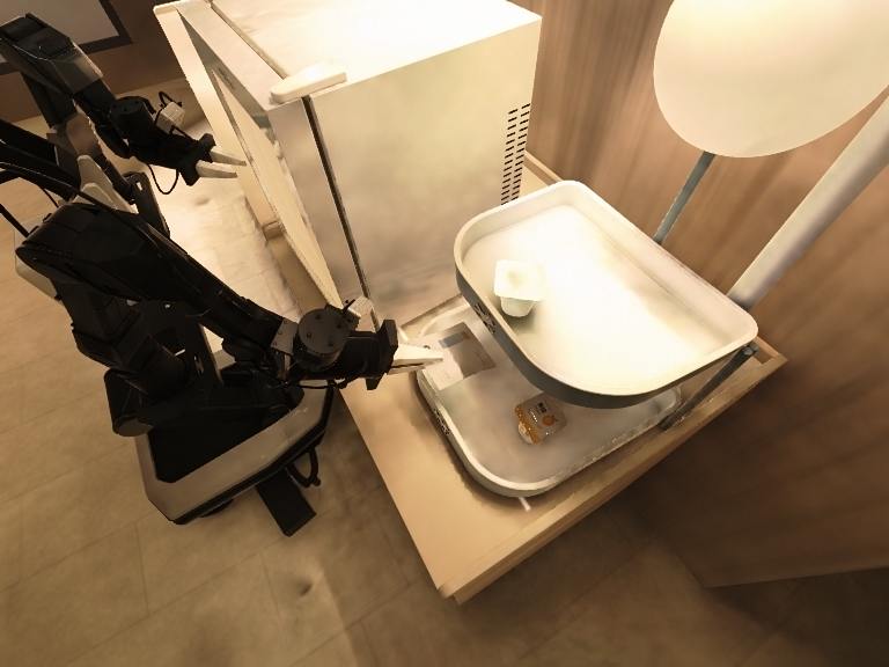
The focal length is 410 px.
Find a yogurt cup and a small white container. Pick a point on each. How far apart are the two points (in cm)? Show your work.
Yogurt cup: at (549, 419), depth ≈ 63.2 cm
Small white container: at (527, 288), depth ≈ 51.8 cm
Difference across the image ≈ 19.5 cm
Depth difference = 63.2 − 51.8 = 11.4 cm
Total distance = √(difference across the image² + depth difference²) = √(19.5² + 11.4²) = 22.6 cm
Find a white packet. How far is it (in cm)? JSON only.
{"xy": [454, 347], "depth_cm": 65.4}
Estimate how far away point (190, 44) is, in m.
1.62
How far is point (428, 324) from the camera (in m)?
0.75
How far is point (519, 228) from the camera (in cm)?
65.6
